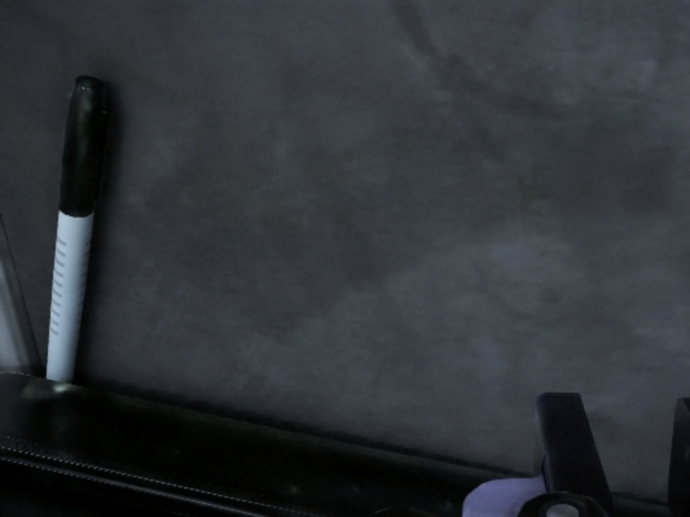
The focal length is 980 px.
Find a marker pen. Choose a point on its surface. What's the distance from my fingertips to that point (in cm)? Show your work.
Where the fingertips would meet: at (622, 443), depth ≈ 16.6 cm
Marker pen: at (74, 276), depth ≈ 35.3 cm
Forward = object depth - fingertip depth = 35.3 - 16.6 = 18.7 cm
Right of the fingertips ≈ -15.8 cm
Down from the fingertips ≈ -2.5 cm
Distance = sqrt(forward^2 + right^2 + down^2) = sqrt(18.7^2 + (-15.8)^2 + (-2.5)^2) = 24.6 cm
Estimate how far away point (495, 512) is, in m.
0.13
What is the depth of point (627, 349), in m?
0.34
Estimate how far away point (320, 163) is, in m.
0.32
